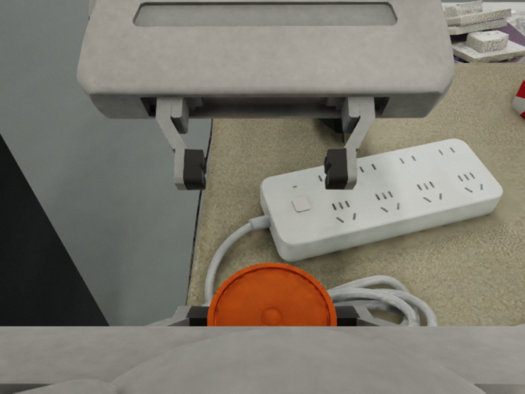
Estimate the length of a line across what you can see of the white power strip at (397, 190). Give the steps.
Real size ≈ 23.4 cm
Edges: (251, 226), (487, 169)
Size in the image = √((487 - 251)² + (226 - 169)²) = 243 px
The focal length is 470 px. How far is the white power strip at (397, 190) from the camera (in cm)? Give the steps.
Distance = focal length · real size / size in the image = 470 · 23.4 / 243 = 45.3 cm
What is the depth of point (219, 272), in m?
0.416
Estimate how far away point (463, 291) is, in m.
0.402
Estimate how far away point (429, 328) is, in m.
0.136
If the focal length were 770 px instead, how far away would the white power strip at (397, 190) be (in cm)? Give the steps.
Distance = focal length · real size / size in the image = 770 · 23.4 / 243 = 74.1 cm
